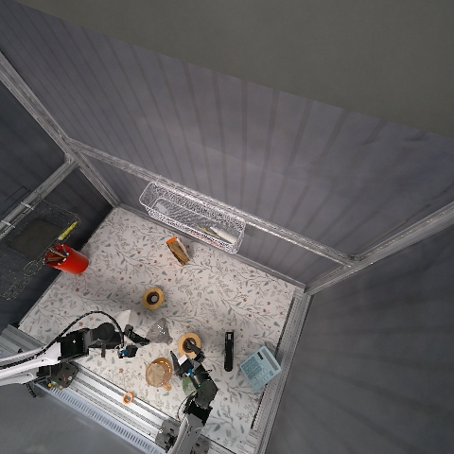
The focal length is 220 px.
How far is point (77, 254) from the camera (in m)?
1.068
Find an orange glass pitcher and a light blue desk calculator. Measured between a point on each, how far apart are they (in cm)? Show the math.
Orange glass pitcher: at (155, 374), depth ≈ 95.7 cm
Light blue desk calculator: at (265, 365), depth ≈ 96.7 cm
Offset in the image plane ≈ 47.0 cm
Depth offset = 96.7 - 95.7 = 1.0 cm
Distance = √(offset in the image plane² + depth offset²) = √(47.0² + 1.0²) = 47.0 cm
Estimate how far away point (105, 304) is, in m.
1.074
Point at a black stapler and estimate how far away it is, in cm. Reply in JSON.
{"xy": [229, 340], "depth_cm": 98.5}
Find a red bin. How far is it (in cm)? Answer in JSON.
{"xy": [75, 257], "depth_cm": 105.1}
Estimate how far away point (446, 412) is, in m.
0.286
